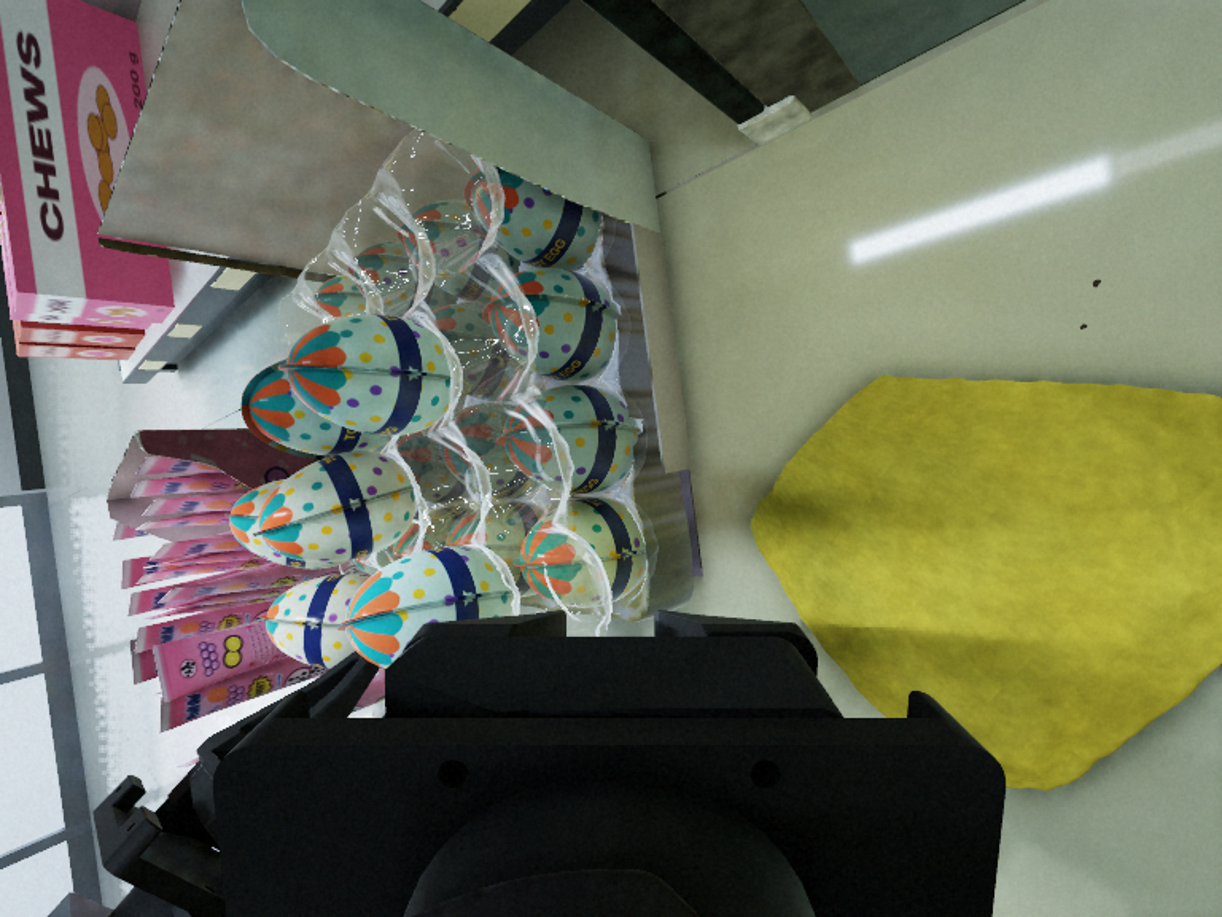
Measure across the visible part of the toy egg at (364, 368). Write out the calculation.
True span ~ 4.5 cm
Endpoints: (364, 315), (364, 432)
Span in pixels = 432 - 315 = 117 px
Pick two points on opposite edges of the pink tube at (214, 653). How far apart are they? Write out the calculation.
True span ~ 3.4 cm
Endpoints: (207, 633), (224, 677)
Span in pixels = sqrt((224 - 207)**2 + (677 - 633)**2) = 47 px
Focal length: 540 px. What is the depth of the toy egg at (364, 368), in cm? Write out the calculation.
Depth = focal length * true span / span in pixels = 540 * 4.5 / 117 = 20.8 cm
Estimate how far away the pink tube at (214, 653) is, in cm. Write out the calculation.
Depth = focal length * true span / span in pixels = 540 * 3.4 / 47 = 39.1 cm
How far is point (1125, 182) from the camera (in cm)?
15.6
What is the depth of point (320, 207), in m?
0.283
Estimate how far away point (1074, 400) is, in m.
0.158
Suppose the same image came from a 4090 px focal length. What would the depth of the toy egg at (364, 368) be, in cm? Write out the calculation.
Depth = focal length * true span / span in pixels = 4090 * 4.5 / 117 = 157.3 cm
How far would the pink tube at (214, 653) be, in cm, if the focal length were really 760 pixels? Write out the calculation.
Depth = focal length * true span / span in pixels = 760 * 3.4 / 47 = 55.0 cm
